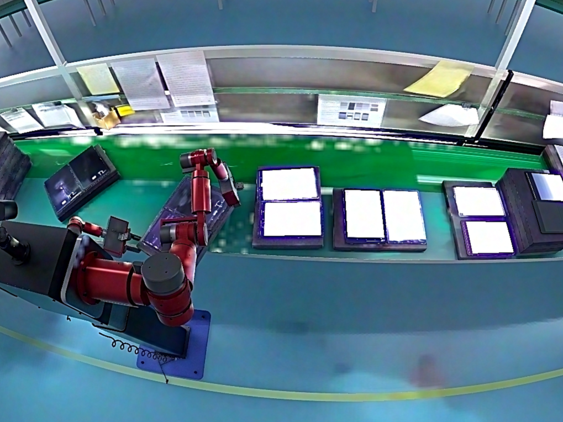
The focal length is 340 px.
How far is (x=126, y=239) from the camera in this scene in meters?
1.240

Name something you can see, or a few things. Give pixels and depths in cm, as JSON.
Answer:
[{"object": "paper sheet", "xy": [339, 110], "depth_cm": 146.8}, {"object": "tablet", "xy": [63, 181], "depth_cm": 146.9}]

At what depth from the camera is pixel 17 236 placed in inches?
28.85

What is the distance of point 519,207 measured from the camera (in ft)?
4.021

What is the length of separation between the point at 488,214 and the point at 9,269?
69.53 inches

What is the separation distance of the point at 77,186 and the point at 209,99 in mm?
776

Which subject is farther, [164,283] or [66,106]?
[66,106]

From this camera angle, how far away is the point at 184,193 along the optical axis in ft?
4.529

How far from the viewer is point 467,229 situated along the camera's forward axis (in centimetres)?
129.2

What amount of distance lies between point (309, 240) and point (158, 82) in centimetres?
95.0

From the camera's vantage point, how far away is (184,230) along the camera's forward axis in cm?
102.3

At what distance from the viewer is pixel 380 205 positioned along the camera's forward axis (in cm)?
136.5

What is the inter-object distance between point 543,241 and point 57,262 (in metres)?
1.688

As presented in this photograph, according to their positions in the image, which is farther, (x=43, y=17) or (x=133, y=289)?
(x=43, y=17)

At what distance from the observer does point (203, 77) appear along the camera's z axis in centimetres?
133.8

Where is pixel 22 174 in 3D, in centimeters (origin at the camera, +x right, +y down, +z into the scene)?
(-149.1, -19.9, 155.0)

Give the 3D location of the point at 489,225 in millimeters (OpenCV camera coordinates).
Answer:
(911, 70, 1295)
